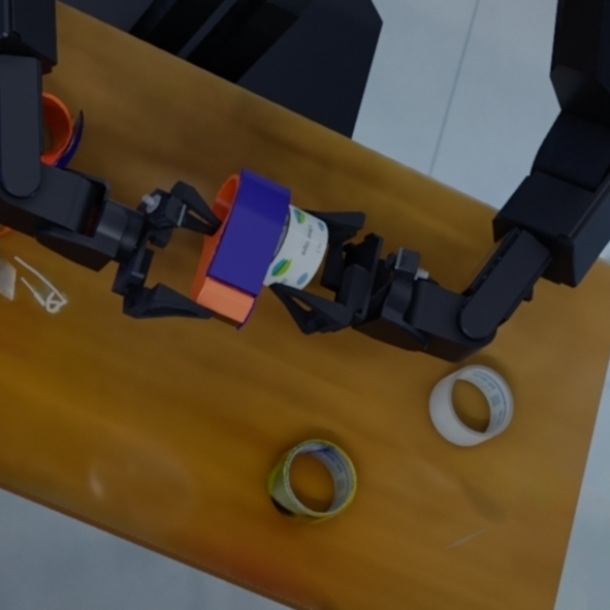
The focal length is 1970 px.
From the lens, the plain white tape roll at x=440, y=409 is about 7.4 ft away.
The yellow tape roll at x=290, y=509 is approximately 0.3 ft in width.
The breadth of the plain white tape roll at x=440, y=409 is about 0.3 ft.
